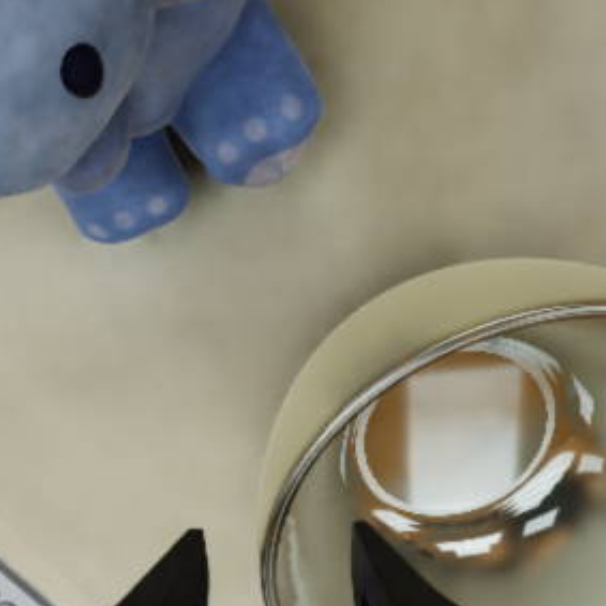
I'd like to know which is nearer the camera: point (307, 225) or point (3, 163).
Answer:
point (3, 163)
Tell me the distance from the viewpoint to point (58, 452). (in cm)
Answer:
15.8 cm
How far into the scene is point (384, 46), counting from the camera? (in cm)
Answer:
13.6 cm
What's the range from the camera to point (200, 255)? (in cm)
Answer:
14.6 cm
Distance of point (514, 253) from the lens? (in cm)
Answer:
15.1 cm
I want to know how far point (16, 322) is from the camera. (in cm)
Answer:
14.7 cm
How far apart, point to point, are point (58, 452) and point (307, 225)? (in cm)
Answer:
10.1 cm
